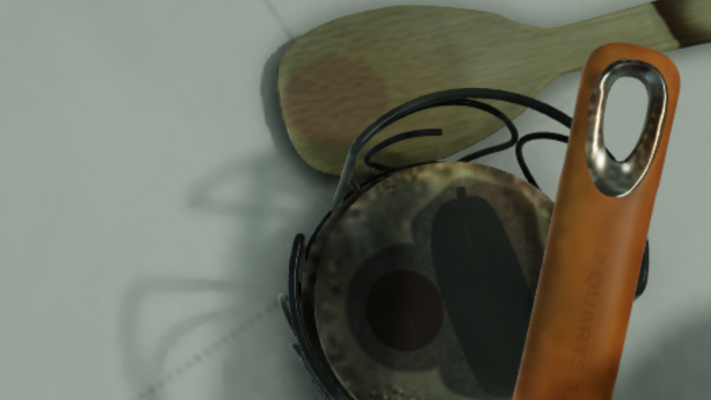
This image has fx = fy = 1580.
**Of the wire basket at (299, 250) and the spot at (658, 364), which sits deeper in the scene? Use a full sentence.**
In this photo, of the wire basket at (299, 250) and the spot at (658, 364), the more distant one is the spot at (658, 364).

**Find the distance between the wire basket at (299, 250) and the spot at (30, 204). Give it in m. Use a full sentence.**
The direct distance between the wire basket at (299, 250) and the spot at (30, 204) works out to 0.136 m.

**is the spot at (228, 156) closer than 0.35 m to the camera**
no

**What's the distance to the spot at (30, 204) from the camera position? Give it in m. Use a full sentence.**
From where the picture was taken, the spot at (30, 204) is about 0.591 m away.

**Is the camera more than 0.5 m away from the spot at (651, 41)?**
yes

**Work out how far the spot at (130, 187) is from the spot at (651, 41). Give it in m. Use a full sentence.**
The spot at (130, 187) and the spot at (651, 41) sit about 0.208 m from each other.

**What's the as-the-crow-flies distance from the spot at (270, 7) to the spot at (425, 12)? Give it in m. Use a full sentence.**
The straight-line distance between the spot at (270, 7) and the spot at (425, 12) is 0.060 m.

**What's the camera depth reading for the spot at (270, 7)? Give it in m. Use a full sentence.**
The spot at (270, 7) is at a depth of 0.616 m.

